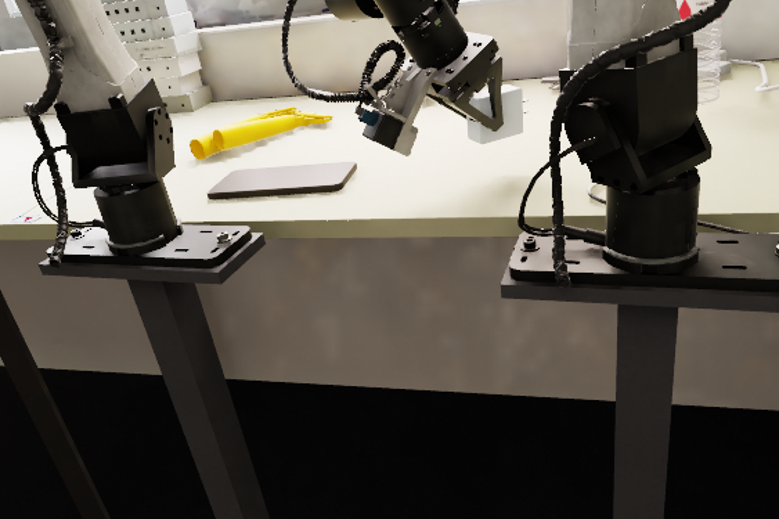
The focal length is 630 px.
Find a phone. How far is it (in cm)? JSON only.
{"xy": [288, 184], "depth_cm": 75.0}
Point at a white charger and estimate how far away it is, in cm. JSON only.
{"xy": [475, 130], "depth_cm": 68.7}
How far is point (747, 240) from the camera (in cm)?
46.8
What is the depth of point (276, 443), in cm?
145.5
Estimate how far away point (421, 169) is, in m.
0.767
